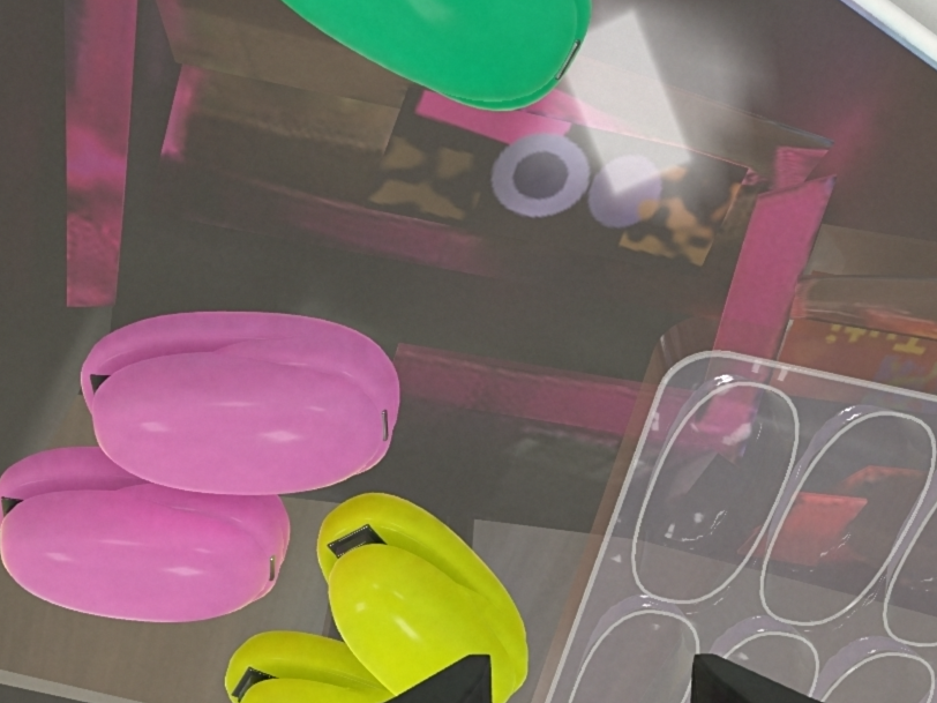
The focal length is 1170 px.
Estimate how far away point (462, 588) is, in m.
0.253
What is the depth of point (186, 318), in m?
0.219
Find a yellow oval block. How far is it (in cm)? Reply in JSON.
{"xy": [414, 622], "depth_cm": 23.9}
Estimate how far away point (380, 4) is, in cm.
16.2
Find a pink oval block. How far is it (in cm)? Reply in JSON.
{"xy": [287, 404], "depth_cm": 20.7}
